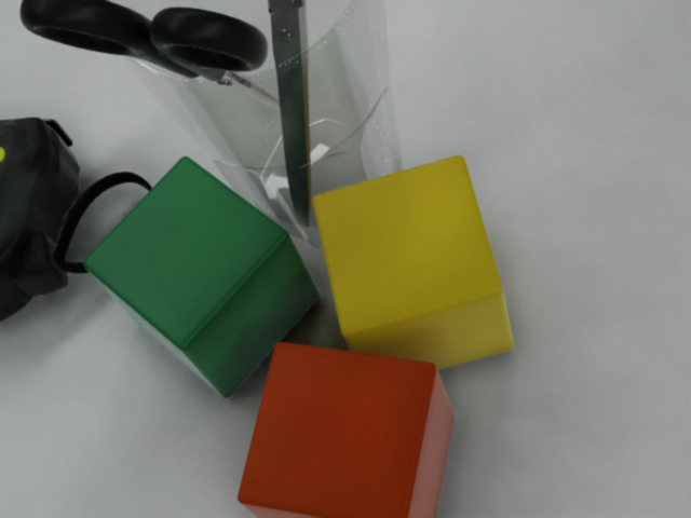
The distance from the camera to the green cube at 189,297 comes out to 37 centimetres.
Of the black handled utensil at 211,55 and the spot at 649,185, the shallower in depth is the black handled utensil at 211,55.
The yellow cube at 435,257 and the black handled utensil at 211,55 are 9 centimetres apart.
